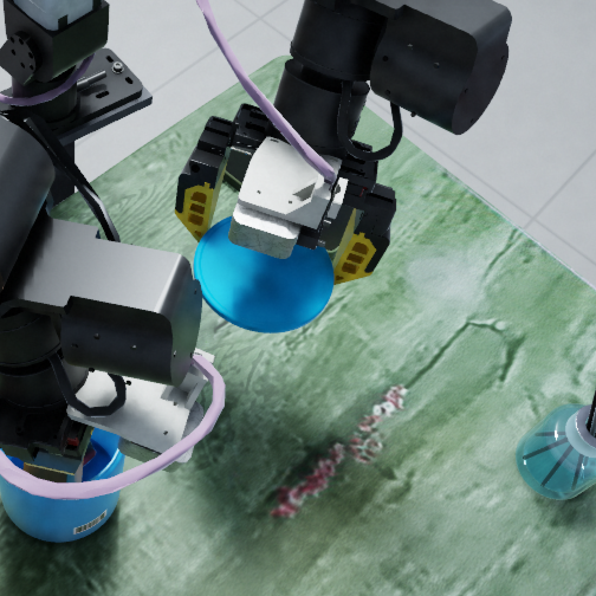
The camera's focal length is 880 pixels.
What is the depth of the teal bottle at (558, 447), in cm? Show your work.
True size ~ 6.5 cm
Edges: (537, 423), (592, 484)
Size in the image = sqrt((592 - 537)**2 + (484 - 423)**2) = 82 px
Distance from the camera = focal length * true size / size in the image = 880 * 6.5 / 82 = 69.8 cm
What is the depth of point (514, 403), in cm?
81.5
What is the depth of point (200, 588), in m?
0.693
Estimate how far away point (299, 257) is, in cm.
63.1
